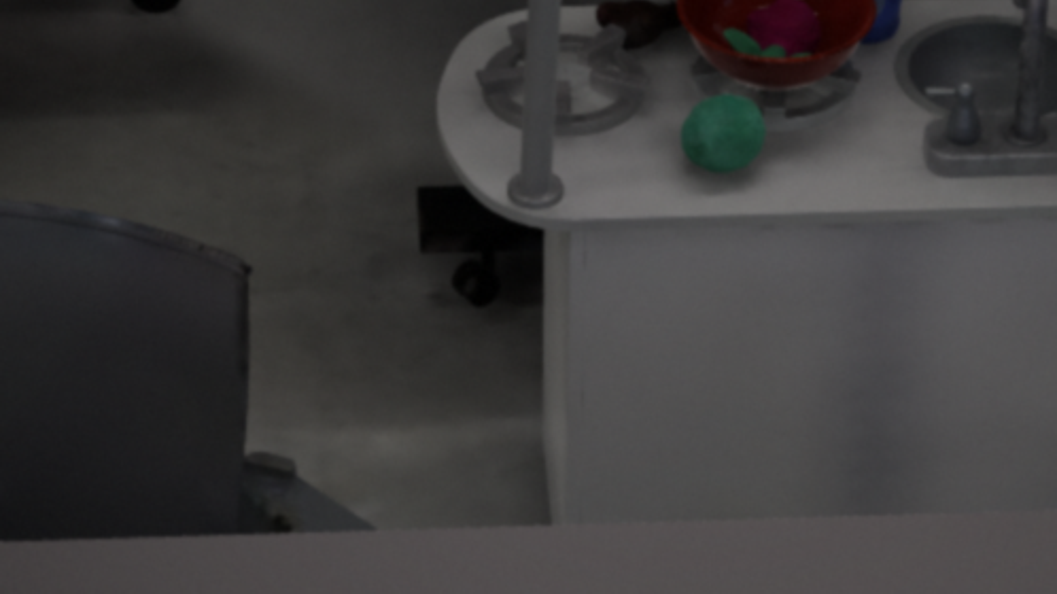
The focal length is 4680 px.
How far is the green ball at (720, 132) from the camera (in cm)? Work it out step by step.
Actual size ≈ 6.6 cm
Edge pixels: (681, 132), (766, 132)
Size in the image = 766 - 681 = 85 px
Depth = focal length * actual size / size in the image = 4680 * 6.6 / 85 = 363.4 cm
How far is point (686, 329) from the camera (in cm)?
369.1
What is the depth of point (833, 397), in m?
3.741
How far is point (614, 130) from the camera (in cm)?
371.6
